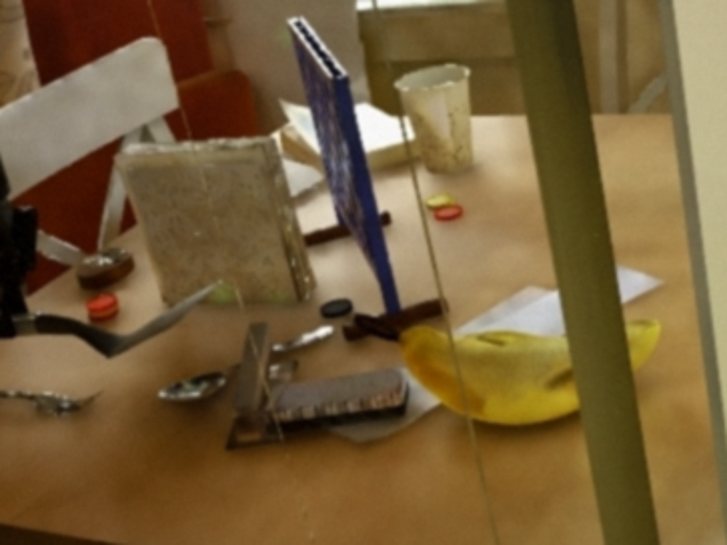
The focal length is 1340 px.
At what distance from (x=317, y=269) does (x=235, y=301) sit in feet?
0.315

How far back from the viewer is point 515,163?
158.6cm

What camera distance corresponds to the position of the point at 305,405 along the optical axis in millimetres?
1110

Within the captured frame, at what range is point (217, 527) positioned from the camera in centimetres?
102.2

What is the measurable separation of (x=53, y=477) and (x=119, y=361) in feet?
0.652

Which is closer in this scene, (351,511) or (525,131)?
(351,511)

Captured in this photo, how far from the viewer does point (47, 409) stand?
1.256 metres

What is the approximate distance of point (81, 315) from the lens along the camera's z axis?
4.756ft

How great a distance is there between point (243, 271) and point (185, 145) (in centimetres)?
13.6

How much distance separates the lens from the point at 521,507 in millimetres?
954

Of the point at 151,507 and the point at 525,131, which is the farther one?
the point at 525,131

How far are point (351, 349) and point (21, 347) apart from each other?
375 millimetres

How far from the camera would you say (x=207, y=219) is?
1352mm

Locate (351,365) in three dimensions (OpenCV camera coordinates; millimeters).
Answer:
(-10, 84, 1211)

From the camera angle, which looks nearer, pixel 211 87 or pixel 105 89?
pixel 105 89

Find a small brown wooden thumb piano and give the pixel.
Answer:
(119, 269)

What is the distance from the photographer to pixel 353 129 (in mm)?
1181

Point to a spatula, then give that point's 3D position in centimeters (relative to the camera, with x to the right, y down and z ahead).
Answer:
(143, 333), at (-18.8, 5.3, 117.7)

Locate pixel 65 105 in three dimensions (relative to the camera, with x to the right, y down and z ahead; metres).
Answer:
(-0.363, -0.204, 1.697)
